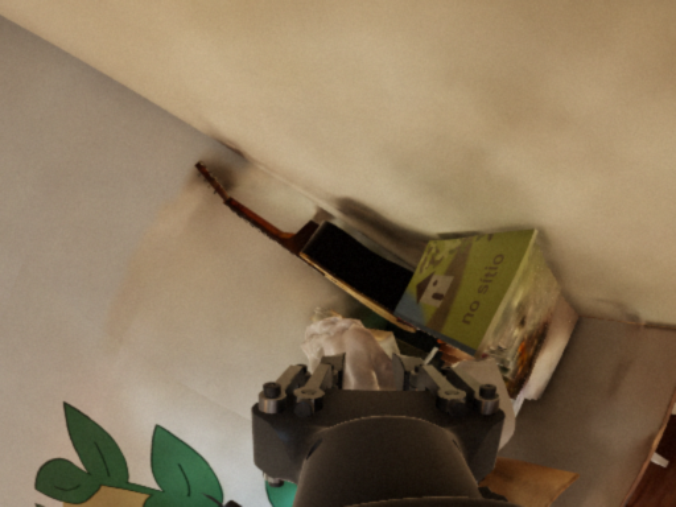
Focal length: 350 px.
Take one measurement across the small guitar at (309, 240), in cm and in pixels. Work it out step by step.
True size ≈ 8.0 cm
Edge pixels: (298, 258), (323, 220)
Size in the image = √((323 − 298)² + (258 − 220)²) = 45 px
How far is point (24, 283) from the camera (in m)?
0.564
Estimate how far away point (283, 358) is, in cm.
69.8
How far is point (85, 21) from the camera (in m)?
0.374
